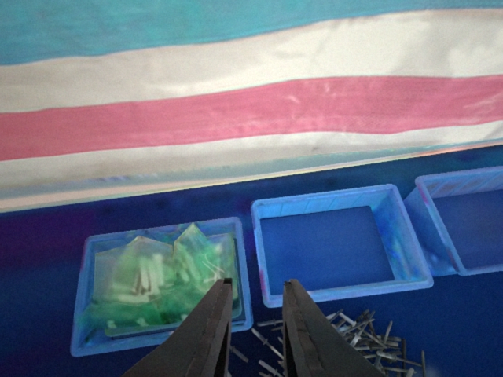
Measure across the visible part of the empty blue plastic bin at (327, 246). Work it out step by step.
Actual span ≈ 14.6 cm
Edge pixels: (257, 254), (415, 234)
Span in the image = √((415 - 257)² + (254 - 234)²) = 159 px
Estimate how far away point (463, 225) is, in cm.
28.8
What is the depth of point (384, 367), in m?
0.236
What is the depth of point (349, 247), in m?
0.281
